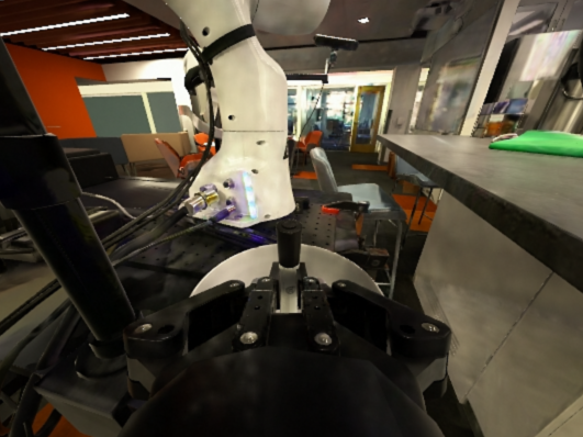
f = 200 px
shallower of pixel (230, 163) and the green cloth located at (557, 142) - pixel (230, 163)
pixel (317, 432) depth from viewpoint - 1 inch
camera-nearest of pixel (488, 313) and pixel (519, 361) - pixel (519, 361)
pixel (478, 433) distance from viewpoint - 30 inches
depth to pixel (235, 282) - 5 inches
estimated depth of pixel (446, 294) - 41 inches
